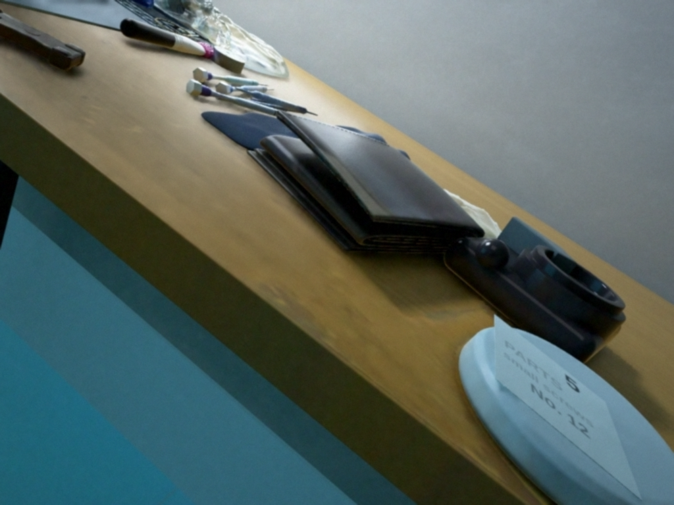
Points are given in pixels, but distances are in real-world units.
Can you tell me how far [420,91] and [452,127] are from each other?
0.063 meters

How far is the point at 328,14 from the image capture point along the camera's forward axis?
0.654 m

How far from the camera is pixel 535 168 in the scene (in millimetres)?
591

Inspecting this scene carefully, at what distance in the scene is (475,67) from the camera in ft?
1.951

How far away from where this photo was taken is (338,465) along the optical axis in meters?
0.800

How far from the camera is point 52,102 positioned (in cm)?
20.2

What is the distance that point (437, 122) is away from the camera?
0.626 m

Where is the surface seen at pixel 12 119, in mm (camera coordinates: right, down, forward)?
(-124, -51, 187)

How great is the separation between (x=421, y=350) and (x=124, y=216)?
11.8cm

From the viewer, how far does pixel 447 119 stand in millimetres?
620

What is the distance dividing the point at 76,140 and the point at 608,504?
0.214 metres

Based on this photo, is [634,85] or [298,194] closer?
[298,194]

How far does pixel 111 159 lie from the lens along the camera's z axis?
186mm

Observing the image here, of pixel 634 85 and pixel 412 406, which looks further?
pixel 634 85

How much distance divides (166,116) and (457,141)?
0.444 m

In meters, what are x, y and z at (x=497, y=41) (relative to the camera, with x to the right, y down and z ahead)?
(0.190, -0.251, 0.579)

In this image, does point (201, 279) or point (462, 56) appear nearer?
point (201, 279)
